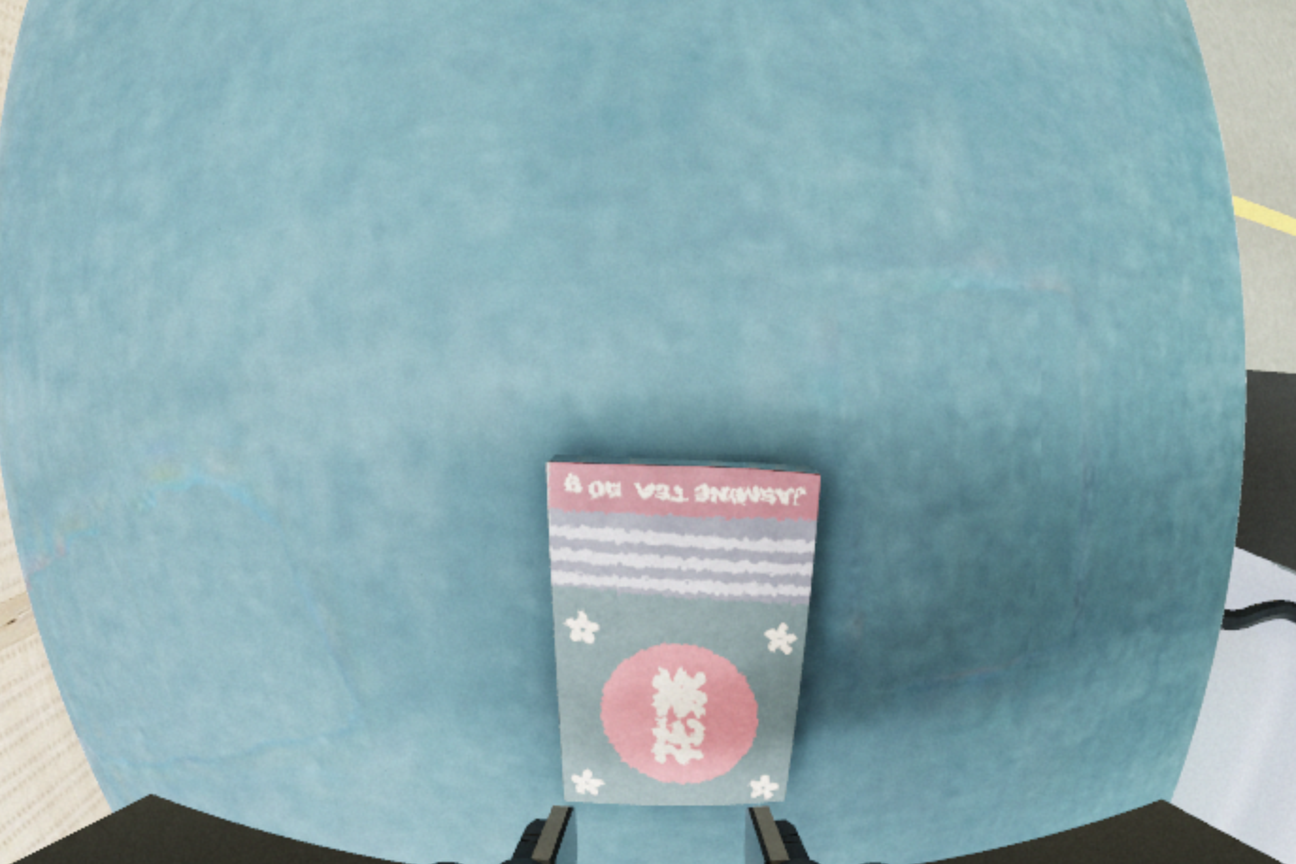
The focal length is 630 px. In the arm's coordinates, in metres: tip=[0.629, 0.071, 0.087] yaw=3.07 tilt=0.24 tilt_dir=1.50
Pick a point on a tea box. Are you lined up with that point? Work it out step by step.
Tea box: pixel (666, 646)
Spot straight below the gripper: (661, 735)
Error right in the image ≈ 0.003 m
Error up in the image ≈ 0.040 m
Image right, in the arm's axes = (cos(yaw), sin(yaw)) = (cos(3.07), sin(3.07)) = (-0.997, 0.072)
Image up, in the arm's axes = (-sin(yaw), cos(yaw)) = (-0.072, -0.997)
Move = error right × image right + error up × image up = 0.003 × (-0.997, 0.072) + 0.040 × (-0.072, -0.997) = (-0.006, -0.040) m
New position = tip + move = (0.629, 0.071) + (-0.006, -0.040) = (0.623, 0.031) m
Length of the move = √((-0.006)² + (-0.040)²) = 0.040 m
Lined up (within 0.02 m)? 0.040 ≥ 0.02, so no
